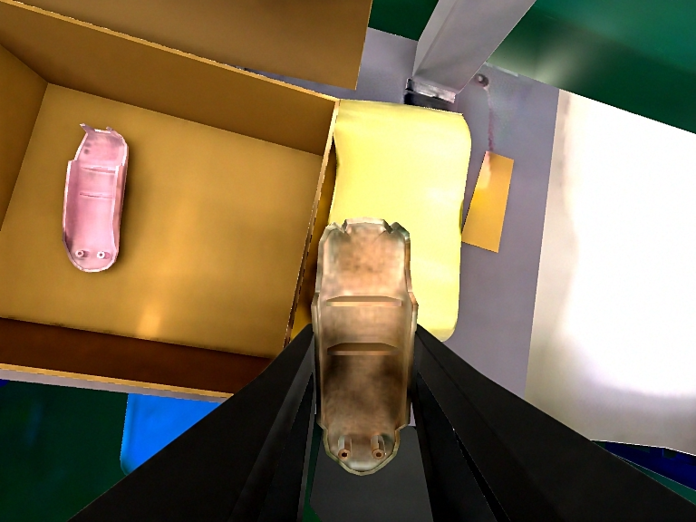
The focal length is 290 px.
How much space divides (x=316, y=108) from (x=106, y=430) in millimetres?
1103

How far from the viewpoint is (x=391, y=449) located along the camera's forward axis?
0.352 feet

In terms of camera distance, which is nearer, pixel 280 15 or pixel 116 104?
pixel 280 15

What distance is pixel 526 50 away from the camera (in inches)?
11.37

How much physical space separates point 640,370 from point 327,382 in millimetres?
332

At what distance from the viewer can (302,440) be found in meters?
0.074

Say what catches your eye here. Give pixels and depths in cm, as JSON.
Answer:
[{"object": "tan elongated plastic shell", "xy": [366, 410], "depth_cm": 10.5}, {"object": "pink elongated plastic shell", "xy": [87, 217], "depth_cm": 19.3}]

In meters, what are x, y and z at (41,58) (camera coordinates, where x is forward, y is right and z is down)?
(0.171, -0.180, -0.119)

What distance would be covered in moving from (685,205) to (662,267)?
0.072 meters

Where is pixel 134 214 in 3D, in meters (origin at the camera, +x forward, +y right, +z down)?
(0.202, -0.148, -0.032)

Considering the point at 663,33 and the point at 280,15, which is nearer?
the point at 280,15

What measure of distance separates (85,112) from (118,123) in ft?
0.069

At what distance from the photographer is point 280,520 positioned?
6.4 cm

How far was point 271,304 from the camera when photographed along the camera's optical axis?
0.700 ft

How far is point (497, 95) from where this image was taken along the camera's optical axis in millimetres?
263

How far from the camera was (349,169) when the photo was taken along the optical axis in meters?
0.207

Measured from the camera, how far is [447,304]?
0.201 metres
